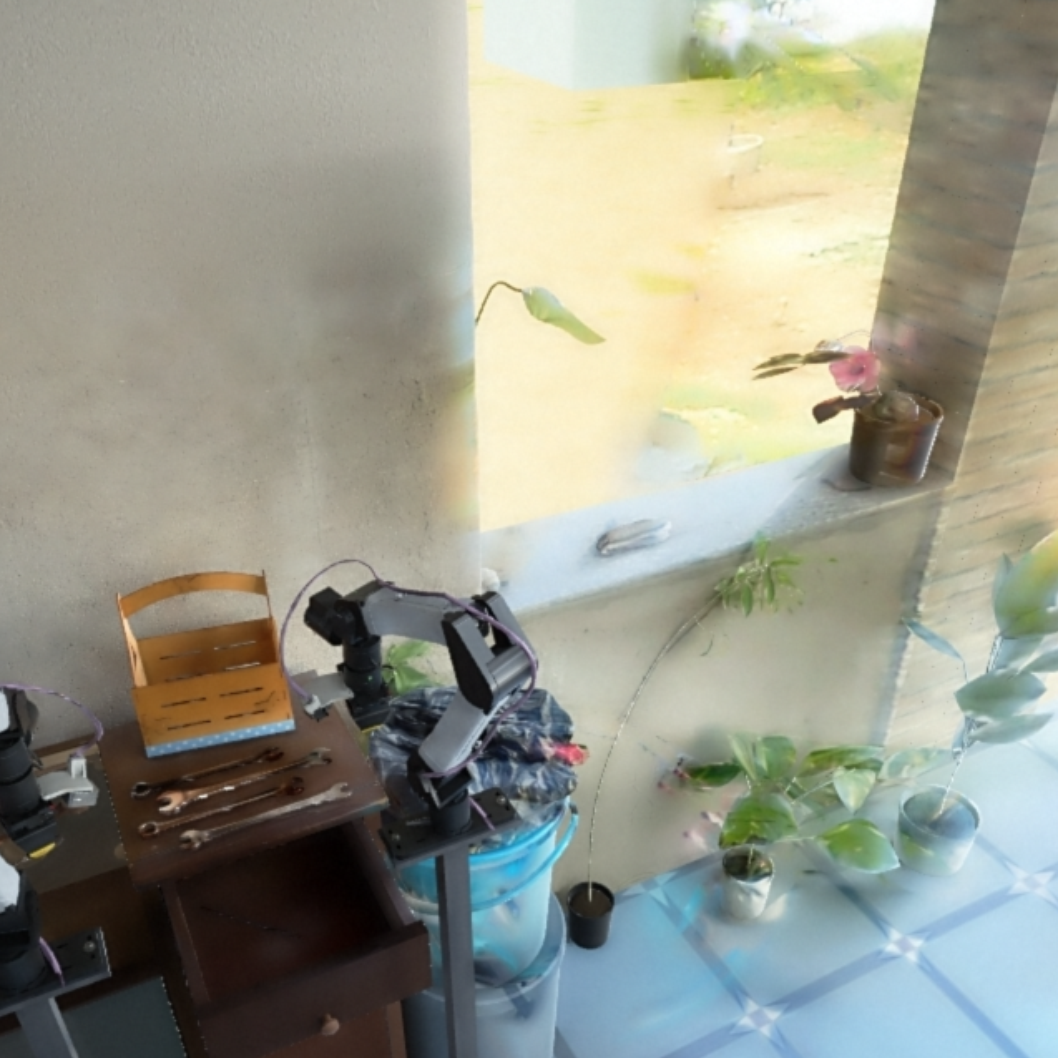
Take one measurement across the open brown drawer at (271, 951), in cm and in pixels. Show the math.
Physical size ≈ 32.5 cm
Edges: (187, 980), (408, 905)
Apparent size = √((408 - 187)² + (980 - 905)²) = 233 px
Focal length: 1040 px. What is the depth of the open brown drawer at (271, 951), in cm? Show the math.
Distance from the camera = focal length · physical size / apparent size = 1040 · 32.5 / 233 = 145.1 cm
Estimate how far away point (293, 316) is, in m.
1.62
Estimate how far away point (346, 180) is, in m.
1.55
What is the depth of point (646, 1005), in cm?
251.1
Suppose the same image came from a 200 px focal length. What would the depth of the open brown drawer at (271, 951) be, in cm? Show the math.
Distance from the camera = focal length · physical size / apparent size = 200 · 32.5 / 233 = 27.9 cm
